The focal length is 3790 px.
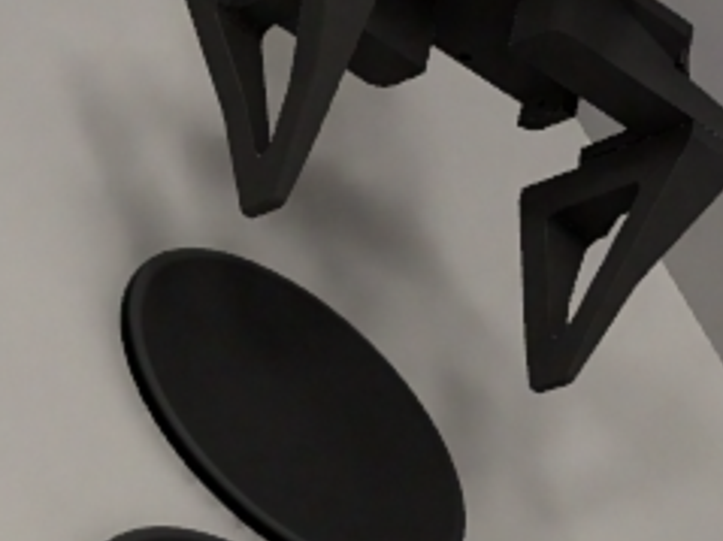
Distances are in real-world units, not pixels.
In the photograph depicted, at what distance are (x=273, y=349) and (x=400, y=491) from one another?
50 mm

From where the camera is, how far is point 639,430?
112.0cm

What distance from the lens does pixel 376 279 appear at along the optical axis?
107.5 centimetres

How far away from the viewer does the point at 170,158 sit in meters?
1.043

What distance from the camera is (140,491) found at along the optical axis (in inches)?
36.25

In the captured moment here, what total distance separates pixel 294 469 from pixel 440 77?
257 mm

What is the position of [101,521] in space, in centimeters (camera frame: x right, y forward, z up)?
(-6.2, 90.1, -6.0)

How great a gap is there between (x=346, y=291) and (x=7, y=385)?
167mm

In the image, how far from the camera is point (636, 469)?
110.1cm

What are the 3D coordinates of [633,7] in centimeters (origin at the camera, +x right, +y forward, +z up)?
(7.2, 100.7, 7.0)

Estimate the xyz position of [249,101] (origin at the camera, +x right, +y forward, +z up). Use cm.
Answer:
(-2.9, 96.6, 4.3)

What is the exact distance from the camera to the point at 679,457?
112.5 cm

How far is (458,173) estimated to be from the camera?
1.156m

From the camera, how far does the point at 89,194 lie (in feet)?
3.283

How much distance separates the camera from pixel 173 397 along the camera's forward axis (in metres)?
0.951

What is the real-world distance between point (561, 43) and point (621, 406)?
16.6 centimetres
